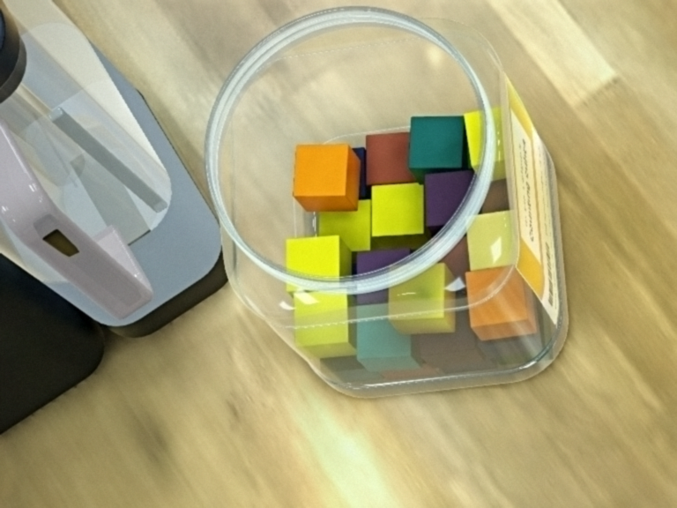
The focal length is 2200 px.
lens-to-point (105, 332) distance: 109.0 centimeters
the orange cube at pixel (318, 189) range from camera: 102.4 centimeters
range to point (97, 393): 108.2 centimeters
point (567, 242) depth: 104.5 centimeters
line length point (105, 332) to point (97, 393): 3.1 centimeters
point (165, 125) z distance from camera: 110.4 centimeters
